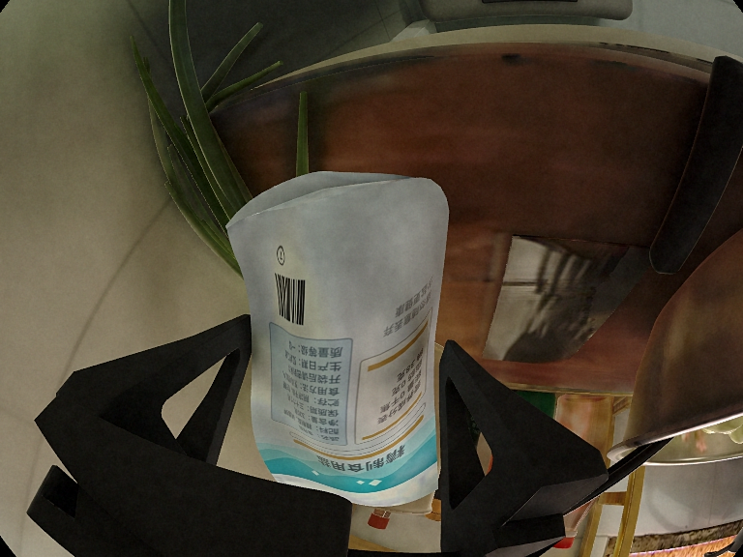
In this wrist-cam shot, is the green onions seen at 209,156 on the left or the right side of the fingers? Left.
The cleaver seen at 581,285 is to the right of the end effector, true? Yes.
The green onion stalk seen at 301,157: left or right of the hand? Left.
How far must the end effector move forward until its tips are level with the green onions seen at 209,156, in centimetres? 6.5cm.
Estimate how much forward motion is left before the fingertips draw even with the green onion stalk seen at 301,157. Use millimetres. 57mm.
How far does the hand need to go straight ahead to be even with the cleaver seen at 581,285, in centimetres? 5.5cm.
